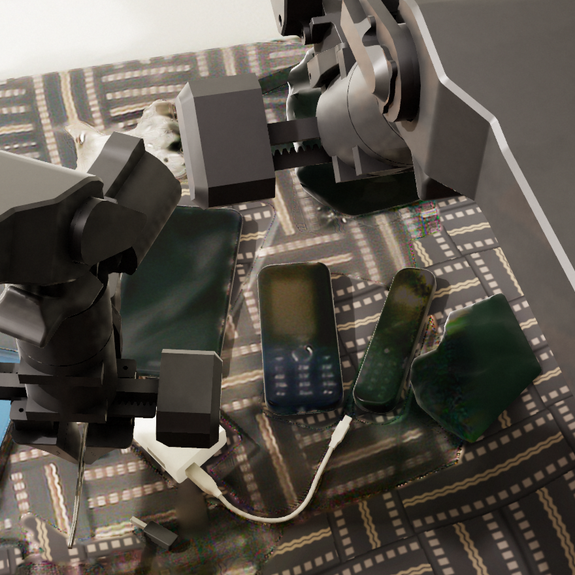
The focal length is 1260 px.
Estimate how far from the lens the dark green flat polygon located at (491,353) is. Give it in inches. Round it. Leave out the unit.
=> 36
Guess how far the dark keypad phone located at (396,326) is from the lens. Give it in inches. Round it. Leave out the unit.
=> 37
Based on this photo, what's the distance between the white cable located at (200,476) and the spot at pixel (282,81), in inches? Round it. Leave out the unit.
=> 16
